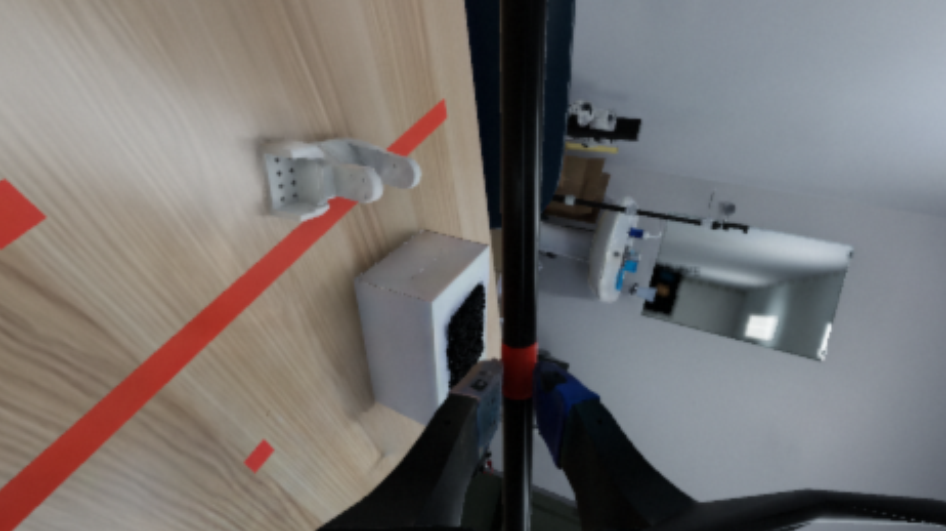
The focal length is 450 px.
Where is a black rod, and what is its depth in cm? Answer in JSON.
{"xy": [517, 39], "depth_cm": 10.6}
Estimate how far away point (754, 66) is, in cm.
138.2
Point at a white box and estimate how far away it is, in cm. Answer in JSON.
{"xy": [406, 380], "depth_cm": 41.7}
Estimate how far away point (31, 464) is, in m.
0.20
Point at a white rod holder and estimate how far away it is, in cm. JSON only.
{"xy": [355, 173], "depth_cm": 28.0}
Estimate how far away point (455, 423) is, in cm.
11.9
